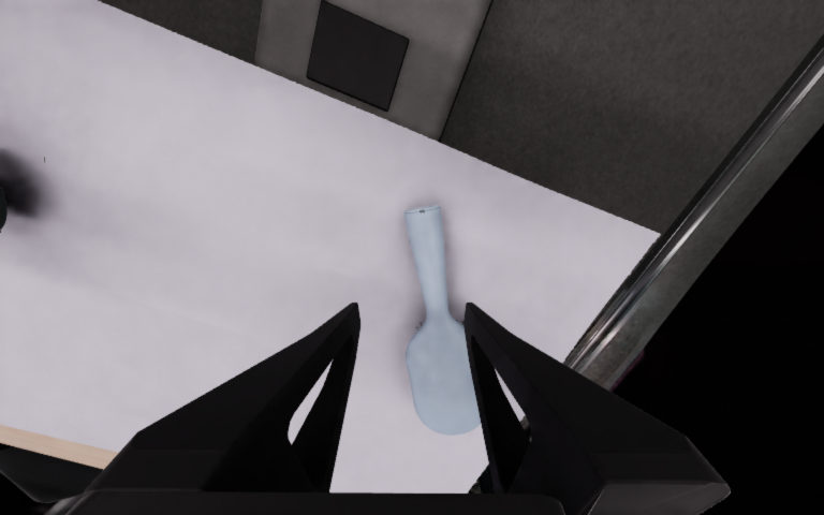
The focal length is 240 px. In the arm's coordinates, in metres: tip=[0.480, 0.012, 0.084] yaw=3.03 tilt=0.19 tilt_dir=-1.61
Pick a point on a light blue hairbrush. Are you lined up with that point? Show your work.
Light blue hairbrush: pixel (446, 350)
Going straight down, the gripper lands at: (414, 256)
Gap right in the image ≈ 0.027 m
Gap up in the image ≈ -0.081 m
Image right, in the arm's axes = (cos(yaw), sin(yaw)) = (cos(3.03), sin(3.03)) = (-0.994, 0.111)
Image up, in the arm's axes = (-sin(yaw), cos(yaw)) = (-0.111, -0.994)
Move = gap right × image right + gap up × image up = 0.027 × (-0.994, 0.111) + (-0.081) × (-0.111, -0.994) = (-0.018, 0.084) m
Target = tip + move = (0.480, 0.012) + (-0.018, 0.084) = (0.462, 0.096) m
Length of the move = √((-0.018)² + 0.084²) = 0.086 m
Lined up (within 0.02 m)? 0.086 ≥ 0.02, so no
